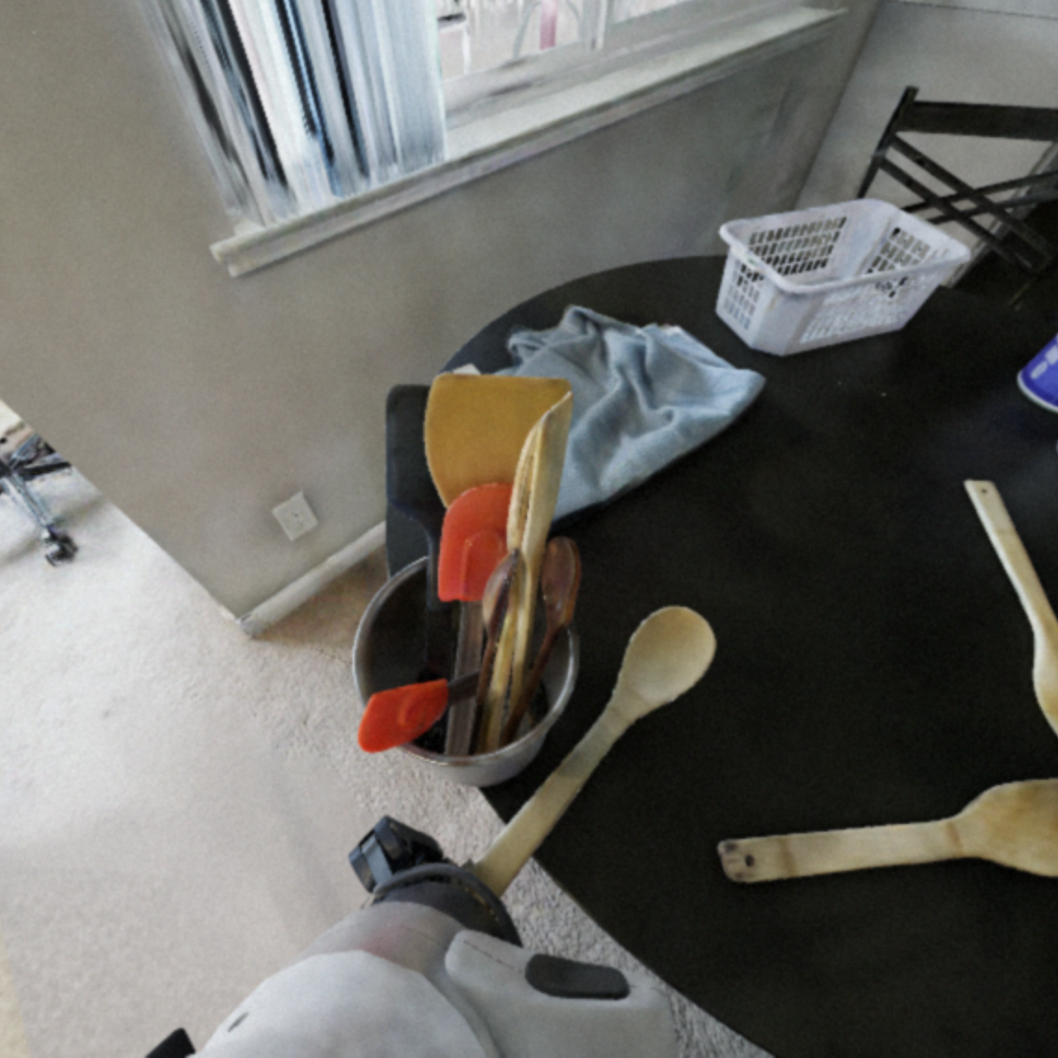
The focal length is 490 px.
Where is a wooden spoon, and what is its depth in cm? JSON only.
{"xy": [689, 643], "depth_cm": 41.1}
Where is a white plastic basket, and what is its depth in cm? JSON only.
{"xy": [806, 322], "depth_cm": 67.0}
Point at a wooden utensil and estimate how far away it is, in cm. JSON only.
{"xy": [1025, 810], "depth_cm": 37.8}
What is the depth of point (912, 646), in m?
0.47
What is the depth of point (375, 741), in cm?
25.8
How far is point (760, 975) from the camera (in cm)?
33.8
